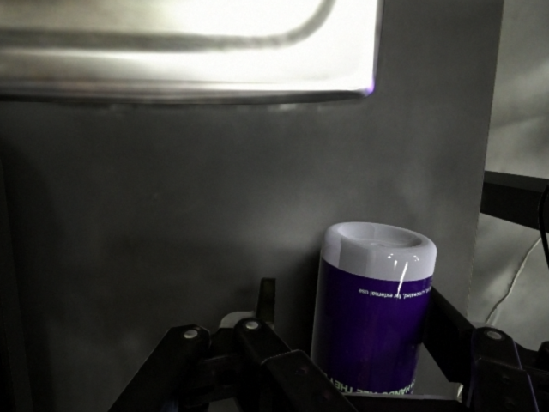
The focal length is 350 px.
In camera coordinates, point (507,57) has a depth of 41.9 inches.
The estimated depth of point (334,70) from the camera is 6.0 inches.
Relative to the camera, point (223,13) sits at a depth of 5.7 inches.
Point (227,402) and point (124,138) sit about 5.5 inches from each other.
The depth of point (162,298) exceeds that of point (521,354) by 2.1 inches.
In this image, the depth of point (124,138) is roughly 5.9 inches.
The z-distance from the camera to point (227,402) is 7.1 inches.
